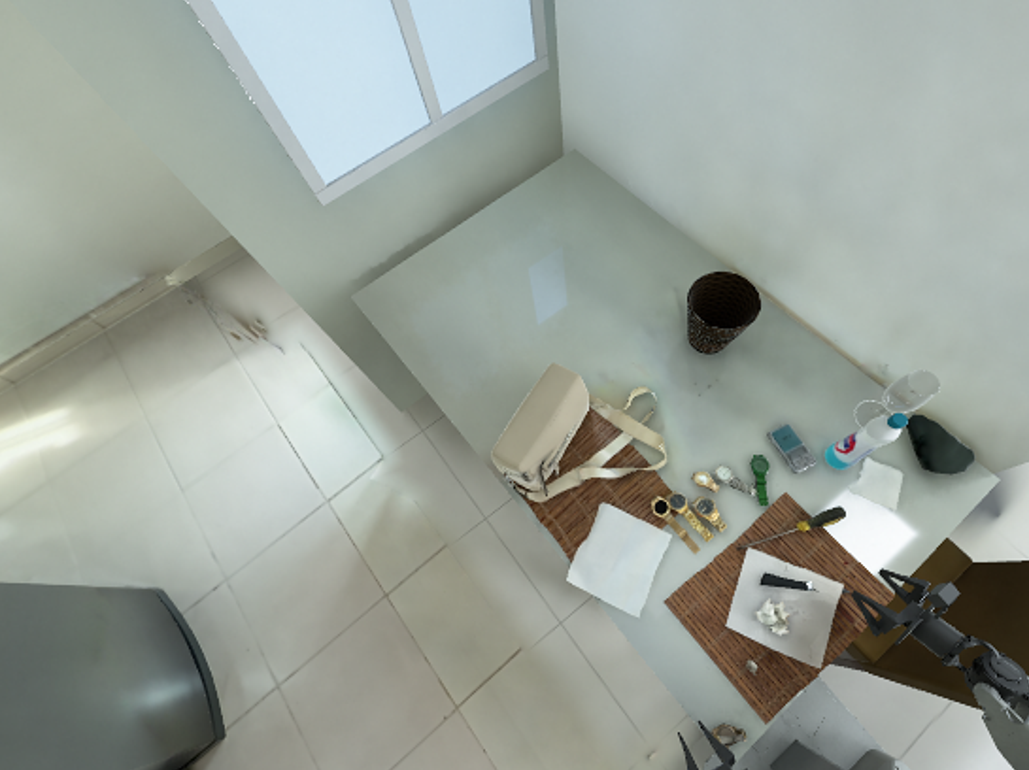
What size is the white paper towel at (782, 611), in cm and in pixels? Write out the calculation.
Actual span ~ 19.0 cm
Edges: (769, 647), (799, 568)
Apparent span = sqrt((799 - 769)**2 + (647 - 568)**2) = 85 px
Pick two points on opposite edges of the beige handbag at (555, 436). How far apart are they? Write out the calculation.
Actual span ~ 34.2 cm
Edges: (512, 417), (634, 471)
Apparent span = sqrt((634 - 512)**2 + (471 - 417)**2) = 133 px
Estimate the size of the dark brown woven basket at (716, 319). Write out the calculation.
Actual span ~ 19.7 cm
Edges: (724, 272), (724, 348)
Apparent span = 348 - 272 = 76 px
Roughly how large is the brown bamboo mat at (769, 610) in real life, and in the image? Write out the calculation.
Actual span ~ 41.0 cm
Edges: (714, 664), (839, 545)
Apparent span = sqrt((839 - 714)**2 + (664 - 545)**2) = 173 px
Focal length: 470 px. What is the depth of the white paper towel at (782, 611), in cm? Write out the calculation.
Distance = focal length * actual span / apparent span = 470 * 19.0 / 85 = 105.1 cm
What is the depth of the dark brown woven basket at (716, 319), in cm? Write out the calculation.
Distance = focal length * actual span / apparent span = 470 * 19.7 / 76 = 121.8 cm
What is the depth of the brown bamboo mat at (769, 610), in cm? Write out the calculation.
Distance = focal length * actual span / apparent span = 470 * 41.0 / 173 = 111.4 cm
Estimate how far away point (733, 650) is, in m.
1.042
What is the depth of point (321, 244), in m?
1.376
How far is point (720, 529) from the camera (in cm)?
113.1
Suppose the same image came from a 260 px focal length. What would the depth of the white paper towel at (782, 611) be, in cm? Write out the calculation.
Distance = focal length * actual span / apparent span = 260 * 19.0 / 85 = 58.1 cm
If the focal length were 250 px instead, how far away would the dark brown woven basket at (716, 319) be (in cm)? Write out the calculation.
Distance = focal length * actual span / apparent span = 250 * 19.7 / 76 = 64.8 cm
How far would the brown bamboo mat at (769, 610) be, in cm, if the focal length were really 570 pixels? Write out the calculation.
Distance = focal length * actual span / apparent span = 570 * 41.0 / 173 = 135.1 cm
